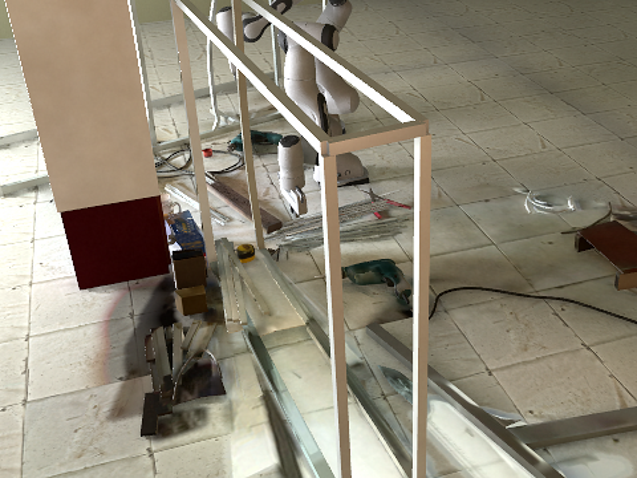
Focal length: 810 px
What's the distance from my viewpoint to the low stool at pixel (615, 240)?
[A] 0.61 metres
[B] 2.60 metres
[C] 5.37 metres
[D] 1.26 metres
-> [B] 2.60 metres
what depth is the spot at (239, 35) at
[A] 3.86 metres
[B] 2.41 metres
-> [B] 2.41 metres
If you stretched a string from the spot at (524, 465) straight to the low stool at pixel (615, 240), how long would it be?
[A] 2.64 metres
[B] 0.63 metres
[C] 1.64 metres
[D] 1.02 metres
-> [D] 1.02 metres
